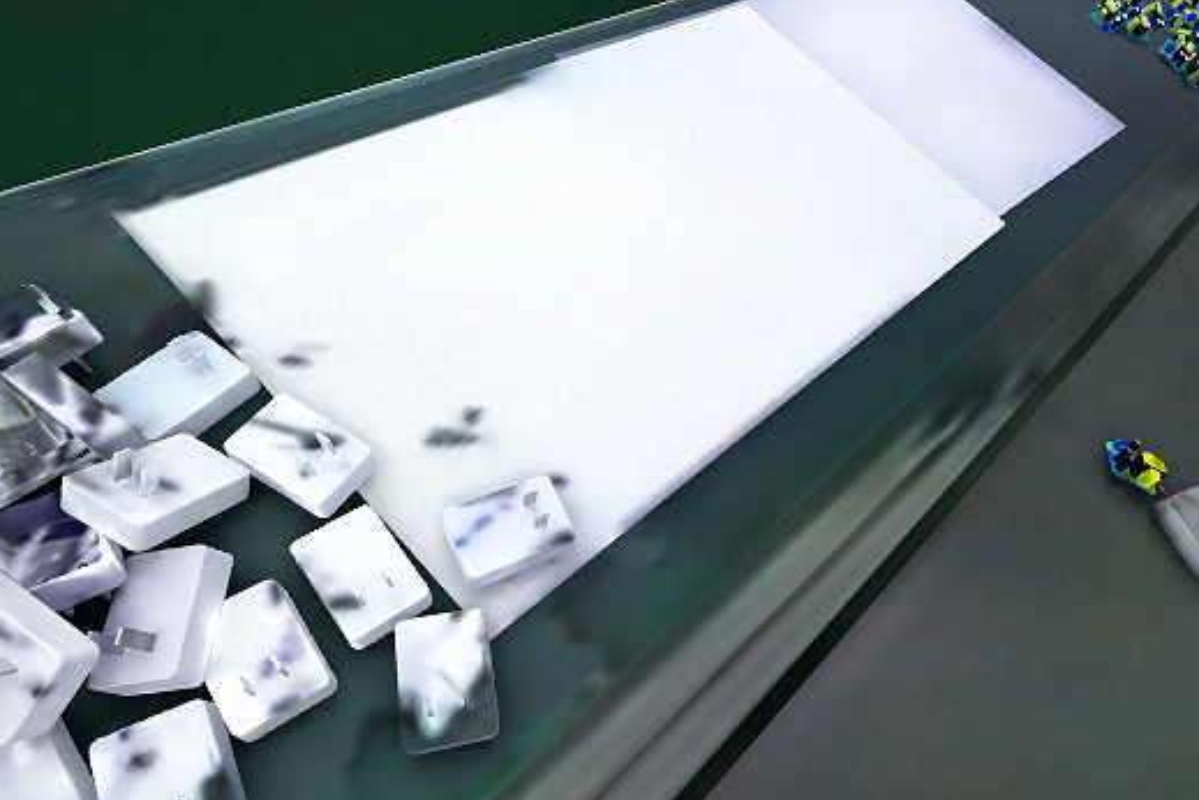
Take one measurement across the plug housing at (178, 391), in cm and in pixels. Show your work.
True span ≈ 4.2 cm
Edges: (153, 354), (203, 429)
Apparent span = √((203 - 153)² + (429 - 354)²) = 90 px
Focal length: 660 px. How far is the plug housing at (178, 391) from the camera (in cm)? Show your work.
Distance = focal length × true span / apparent span = 660 × 4.2 / 90 = 30.8 cm
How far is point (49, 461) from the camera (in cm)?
26.6
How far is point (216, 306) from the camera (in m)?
0.340
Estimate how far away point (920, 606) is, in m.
0.371
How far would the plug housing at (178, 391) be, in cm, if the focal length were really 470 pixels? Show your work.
Distance = focal length × true span / apparent span = 470 × 4.2 / 90 = 21.9 cm
